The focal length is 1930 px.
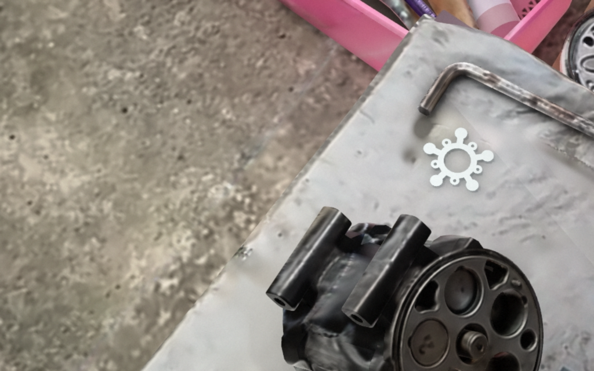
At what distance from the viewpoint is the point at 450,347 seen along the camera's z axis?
4.250ft

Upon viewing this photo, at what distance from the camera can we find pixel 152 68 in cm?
186.1

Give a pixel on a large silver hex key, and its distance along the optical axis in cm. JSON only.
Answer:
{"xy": [447, 79], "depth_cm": 155.6}

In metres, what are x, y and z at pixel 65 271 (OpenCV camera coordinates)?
(-0.214, 0.079, 1.777)

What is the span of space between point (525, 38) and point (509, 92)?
23.2cm

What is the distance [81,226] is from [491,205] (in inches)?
17.63

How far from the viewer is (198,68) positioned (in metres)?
1.860

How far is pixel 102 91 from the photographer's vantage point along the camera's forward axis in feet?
6.079

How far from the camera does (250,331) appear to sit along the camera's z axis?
1485mm

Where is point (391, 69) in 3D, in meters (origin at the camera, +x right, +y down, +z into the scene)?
(0.078, -0.095, 1.575)

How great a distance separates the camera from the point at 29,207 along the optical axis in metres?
1.805

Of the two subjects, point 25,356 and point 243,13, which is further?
point 243,13

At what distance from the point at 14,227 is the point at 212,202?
185 mm

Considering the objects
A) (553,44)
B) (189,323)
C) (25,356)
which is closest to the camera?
(189,323)

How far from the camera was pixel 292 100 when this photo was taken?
184.1cm

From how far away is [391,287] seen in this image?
1.277 meters

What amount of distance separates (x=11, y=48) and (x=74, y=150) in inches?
5.09
